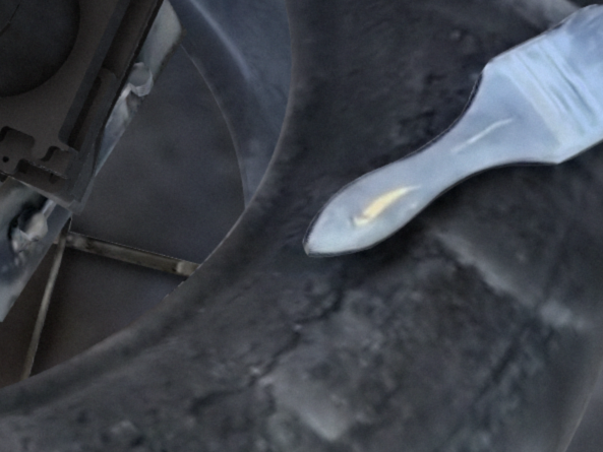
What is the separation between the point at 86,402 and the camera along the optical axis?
0.820m

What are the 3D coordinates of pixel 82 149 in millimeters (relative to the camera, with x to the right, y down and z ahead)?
(-80, -28, 839)

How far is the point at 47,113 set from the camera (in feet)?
2.701

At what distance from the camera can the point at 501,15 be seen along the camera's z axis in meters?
0.914

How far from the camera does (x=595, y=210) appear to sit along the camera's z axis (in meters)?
0.883

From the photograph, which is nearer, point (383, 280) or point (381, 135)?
point (383, 280)

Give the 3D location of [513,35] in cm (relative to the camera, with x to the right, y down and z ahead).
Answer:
(8.4, -7.6, 90.9)

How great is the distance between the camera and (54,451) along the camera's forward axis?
0.792 metres

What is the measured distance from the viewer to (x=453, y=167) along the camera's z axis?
0.854 m

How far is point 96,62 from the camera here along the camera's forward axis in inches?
32.58

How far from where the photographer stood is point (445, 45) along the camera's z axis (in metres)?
0.910

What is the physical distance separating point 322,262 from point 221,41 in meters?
0.287

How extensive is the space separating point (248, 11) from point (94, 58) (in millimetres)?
365

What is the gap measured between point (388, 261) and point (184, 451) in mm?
113

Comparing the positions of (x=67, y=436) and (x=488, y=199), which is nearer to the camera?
(x=67, y=436)

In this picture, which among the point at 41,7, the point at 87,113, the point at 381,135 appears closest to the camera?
the point at 41,7

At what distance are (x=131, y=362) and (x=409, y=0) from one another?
196 mm
